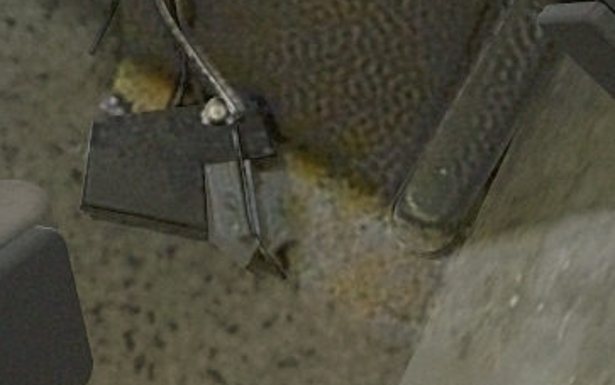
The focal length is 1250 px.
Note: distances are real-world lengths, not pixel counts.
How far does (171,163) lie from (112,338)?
0.18 metres

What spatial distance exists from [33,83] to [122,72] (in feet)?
0.30

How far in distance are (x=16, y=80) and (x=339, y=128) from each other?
0.34 m

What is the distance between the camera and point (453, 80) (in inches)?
53.93

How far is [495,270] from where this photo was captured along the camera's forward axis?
3.919 feet

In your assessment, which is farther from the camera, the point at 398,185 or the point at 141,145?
the point at 398,185

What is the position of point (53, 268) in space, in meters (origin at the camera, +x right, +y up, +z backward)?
(-0.030, -0.009, -0.147)

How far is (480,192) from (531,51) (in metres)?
0.16

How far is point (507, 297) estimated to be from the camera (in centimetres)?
112.3

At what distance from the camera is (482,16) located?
1.39 m

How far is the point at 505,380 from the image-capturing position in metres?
1.02

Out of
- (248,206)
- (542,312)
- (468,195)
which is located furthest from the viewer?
(468,195)

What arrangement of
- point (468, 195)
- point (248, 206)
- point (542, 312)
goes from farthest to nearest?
point (468, 195) → point (248, 206) → point (542, 312)

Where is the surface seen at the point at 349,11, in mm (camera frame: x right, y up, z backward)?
(46, 197, -1356)

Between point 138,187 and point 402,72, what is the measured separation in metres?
0.32

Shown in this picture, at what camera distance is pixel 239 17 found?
1327 mm

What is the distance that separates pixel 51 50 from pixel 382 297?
0.42 meters

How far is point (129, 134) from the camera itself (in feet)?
4.07

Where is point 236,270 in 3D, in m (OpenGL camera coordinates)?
(-0.072, -0.079, -1.282)

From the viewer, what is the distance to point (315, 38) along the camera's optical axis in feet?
4.40

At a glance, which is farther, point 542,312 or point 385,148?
point 385,148

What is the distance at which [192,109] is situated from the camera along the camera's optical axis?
49.53 inches
